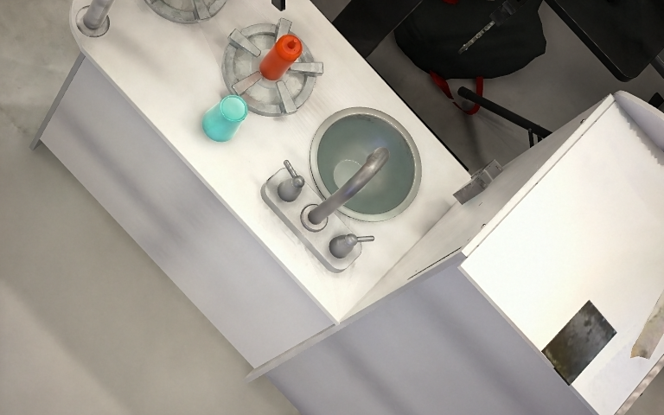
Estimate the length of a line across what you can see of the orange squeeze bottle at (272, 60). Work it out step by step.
True size ~ 3.4 cm
Endpoints: (265, 55), (285, 71)
Size in the image = sqrt((285 - 265)**2 + (71 - 55)**2) = 26 px
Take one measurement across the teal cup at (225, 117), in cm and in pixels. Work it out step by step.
True size ~ 4.4 cm
Endpoints: (213, 106), (237, 129)
Size in the image = sqrt((237 - 213)**2 + (129 - 106)**2) = 33 px
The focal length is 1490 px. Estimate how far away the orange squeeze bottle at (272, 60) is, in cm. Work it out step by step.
Distance = focal length * true size / size in the image = 1490 * 3.4 / 26 = 194.8 cm
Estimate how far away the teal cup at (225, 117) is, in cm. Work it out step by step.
Distance = focal length * true size / size in the image = 1490 * 4.4 / 33 = 198.7 cm
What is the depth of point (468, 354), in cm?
180.5
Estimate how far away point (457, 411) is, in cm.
193.1
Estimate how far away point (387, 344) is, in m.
1.942
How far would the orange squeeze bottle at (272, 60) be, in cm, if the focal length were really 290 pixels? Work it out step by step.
Distance = focal length * true size / size in the image = 290 * 3.4 / 26 = 37.9 cm
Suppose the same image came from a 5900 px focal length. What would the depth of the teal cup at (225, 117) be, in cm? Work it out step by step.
Distance = focal length * true size / size in the image = 5900 * 4.4 / 33 = 786.7 cm
